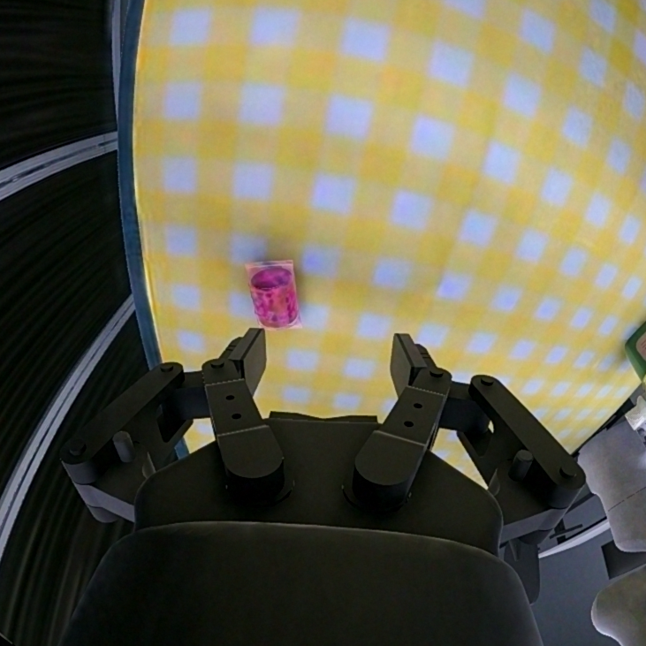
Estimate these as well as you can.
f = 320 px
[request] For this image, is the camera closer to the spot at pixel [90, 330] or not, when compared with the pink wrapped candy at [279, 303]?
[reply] no
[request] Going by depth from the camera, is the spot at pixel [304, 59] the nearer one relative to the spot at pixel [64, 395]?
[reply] yes
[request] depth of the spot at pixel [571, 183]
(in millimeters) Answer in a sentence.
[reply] In camera coordinates, the spot at pixel [571, 183] has a depth of 180 mm.
